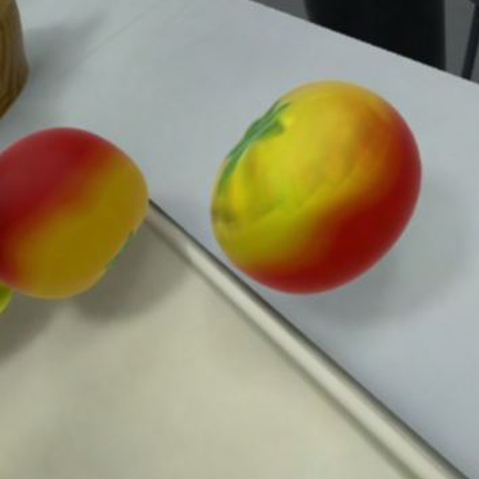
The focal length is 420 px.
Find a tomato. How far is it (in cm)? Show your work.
Location: (73, 234)
Edges: (0, 281), (106, 139)
Size in the image = √((106 − 0)² + (281 − 139)²) = 177 px
Real size ≈ 6.5 cm
Distance = focal length × real size / size in the image = 420 × 6.5 / 177 = 15.4 cm
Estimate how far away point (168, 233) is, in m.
0.188
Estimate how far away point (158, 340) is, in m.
0.164
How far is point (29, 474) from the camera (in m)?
0.151
